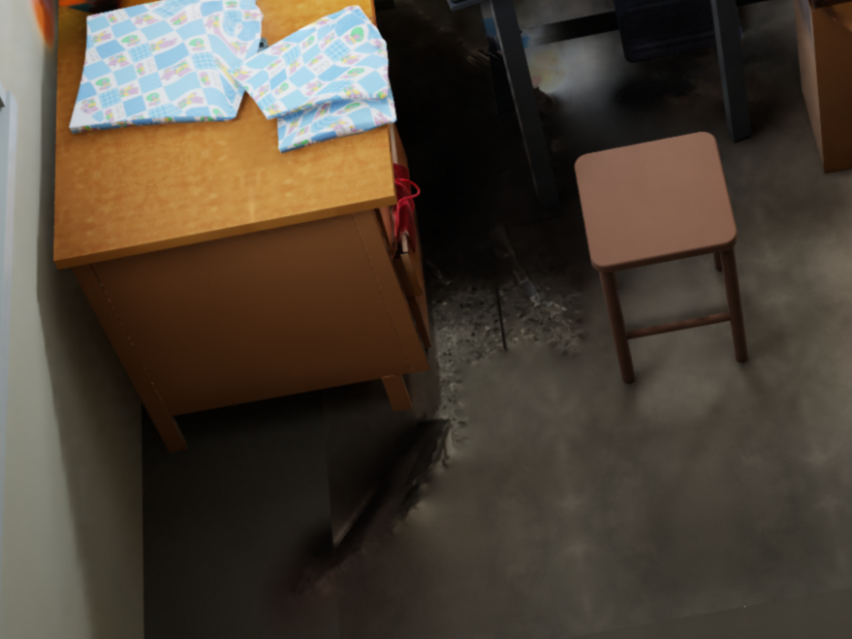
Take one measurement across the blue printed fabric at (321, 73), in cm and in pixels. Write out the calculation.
Physical span ≈ 27.5 cm
Edge pixels: (259, 107), (385, 40)
Span in the image = sqrt((385 - 259)^2 + (107 - 40)^2) = 143 px
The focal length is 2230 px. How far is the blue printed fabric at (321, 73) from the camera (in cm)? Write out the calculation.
Distance from the camera = focal length * physical span / span in the image = 2230 * 27.5 / 143 = 428.8 cm
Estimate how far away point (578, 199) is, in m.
5.008
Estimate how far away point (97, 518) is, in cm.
432.2
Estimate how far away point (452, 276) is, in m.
4.934
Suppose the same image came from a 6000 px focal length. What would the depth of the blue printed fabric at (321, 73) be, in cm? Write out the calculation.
Distance from the camera = focal length * physical span / span in the image = 6000 * 27.5 / 143 = 1153.8 cm
